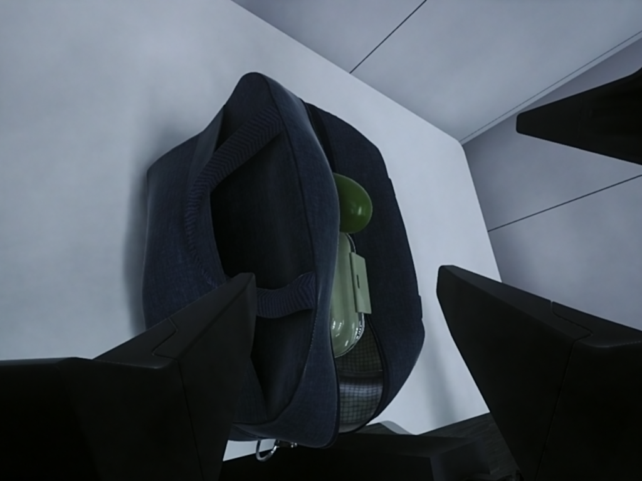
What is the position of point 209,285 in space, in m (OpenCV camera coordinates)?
(-0.075, 0.030, 0.243)

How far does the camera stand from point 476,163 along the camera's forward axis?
0.905m

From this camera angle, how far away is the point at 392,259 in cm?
30.0

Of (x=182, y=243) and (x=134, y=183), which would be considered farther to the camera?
(x=134, y=183)

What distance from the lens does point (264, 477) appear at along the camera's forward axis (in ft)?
2.385

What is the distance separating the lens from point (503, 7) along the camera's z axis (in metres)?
0.591

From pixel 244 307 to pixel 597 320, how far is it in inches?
2.96

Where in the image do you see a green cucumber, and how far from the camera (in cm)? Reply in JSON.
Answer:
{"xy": [355, 208], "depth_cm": 24.6}

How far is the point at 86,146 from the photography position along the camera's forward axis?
0.321 meters

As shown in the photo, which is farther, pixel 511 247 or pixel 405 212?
pixel 511 247

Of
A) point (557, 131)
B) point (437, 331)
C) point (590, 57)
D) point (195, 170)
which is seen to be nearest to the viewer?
point (557, 131)

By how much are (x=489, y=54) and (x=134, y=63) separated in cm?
61.0

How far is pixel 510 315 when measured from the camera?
76 mm

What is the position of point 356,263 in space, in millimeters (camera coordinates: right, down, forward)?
(27, 17, 274)

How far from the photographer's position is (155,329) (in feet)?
0.231

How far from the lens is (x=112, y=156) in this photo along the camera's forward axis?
0.333 m

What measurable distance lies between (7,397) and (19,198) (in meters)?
0.314

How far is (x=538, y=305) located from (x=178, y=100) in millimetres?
418
